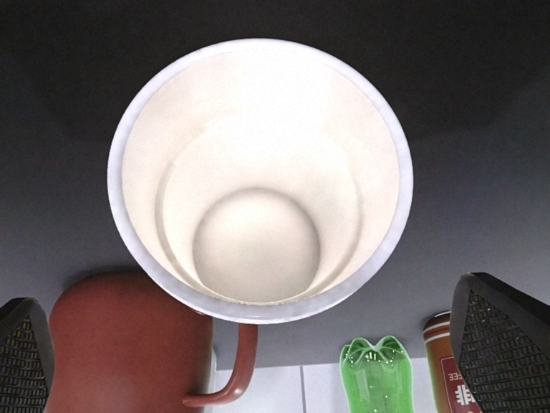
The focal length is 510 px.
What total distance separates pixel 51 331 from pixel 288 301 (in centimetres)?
17.8

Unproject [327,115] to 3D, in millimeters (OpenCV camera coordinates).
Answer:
(16, -27, 152)

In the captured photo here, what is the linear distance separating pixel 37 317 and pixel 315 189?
4.11 inches

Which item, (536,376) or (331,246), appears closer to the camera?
(536,376)

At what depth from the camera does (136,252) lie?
0.115 meters

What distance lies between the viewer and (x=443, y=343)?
1.234 ft

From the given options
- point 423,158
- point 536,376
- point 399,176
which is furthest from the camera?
point 423,158

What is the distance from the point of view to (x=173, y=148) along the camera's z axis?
0.506 ft

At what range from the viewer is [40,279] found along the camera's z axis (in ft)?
0.949

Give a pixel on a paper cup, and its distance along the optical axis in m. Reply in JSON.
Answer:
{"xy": [273, 191], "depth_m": 0.206}

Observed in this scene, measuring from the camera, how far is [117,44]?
0.138 metres

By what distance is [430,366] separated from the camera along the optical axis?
0.387m

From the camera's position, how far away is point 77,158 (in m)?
0.185

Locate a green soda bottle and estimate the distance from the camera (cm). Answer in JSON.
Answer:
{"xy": [377, 388], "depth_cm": 42.4}

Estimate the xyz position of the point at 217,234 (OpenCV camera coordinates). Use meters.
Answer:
(-0.022, 0.011, 0.199)

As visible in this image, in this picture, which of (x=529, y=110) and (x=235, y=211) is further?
(x=235, y=211)

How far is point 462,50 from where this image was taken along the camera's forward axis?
0.483ft

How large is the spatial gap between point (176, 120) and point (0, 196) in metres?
0.103
